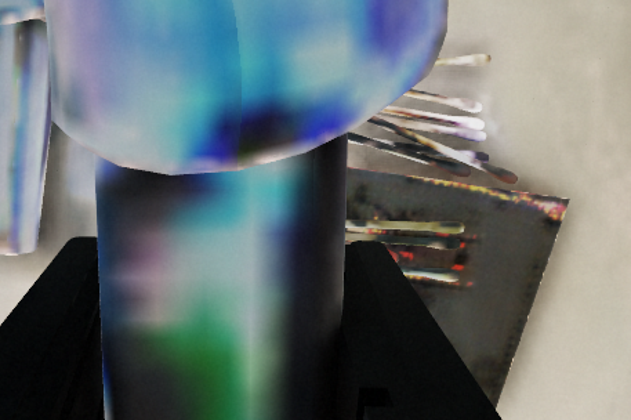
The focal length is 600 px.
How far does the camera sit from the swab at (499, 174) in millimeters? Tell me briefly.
I'd say 210 millimetres.
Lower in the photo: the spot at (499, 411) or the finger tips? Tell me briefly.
The spot at (499, 411) is lower in the photo.
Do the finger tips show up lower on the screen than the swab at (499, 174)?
Yes.
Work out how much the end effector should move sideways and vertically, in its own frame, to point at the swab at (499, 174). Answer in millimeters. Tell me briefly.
It's 92 millimetres to the right and 31 millimetres down.
